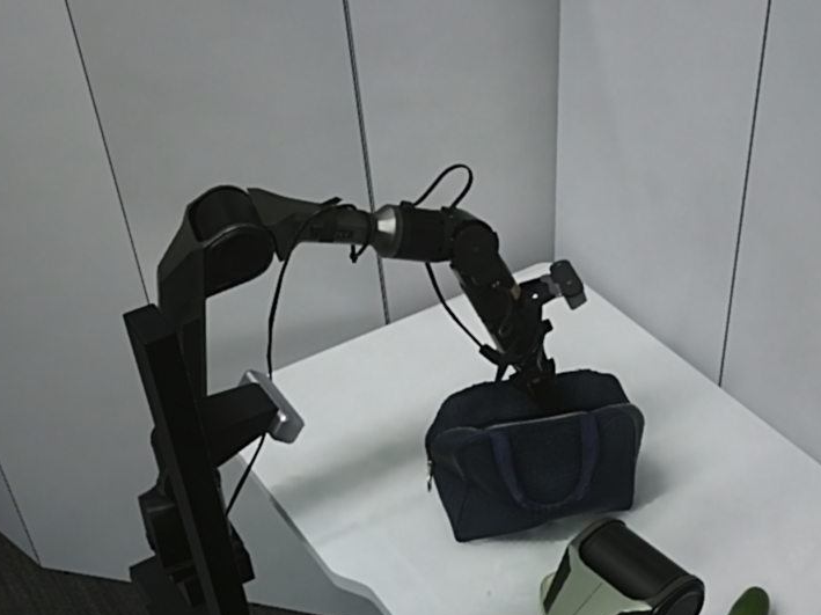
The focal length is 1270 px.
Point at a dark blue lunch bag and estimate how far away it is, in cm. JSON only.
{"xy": [506, 465], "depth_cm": 142.5}
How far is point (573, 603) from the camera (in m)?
0.939
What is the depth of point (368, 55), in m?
1.647
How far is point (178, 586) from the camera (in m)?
1.519
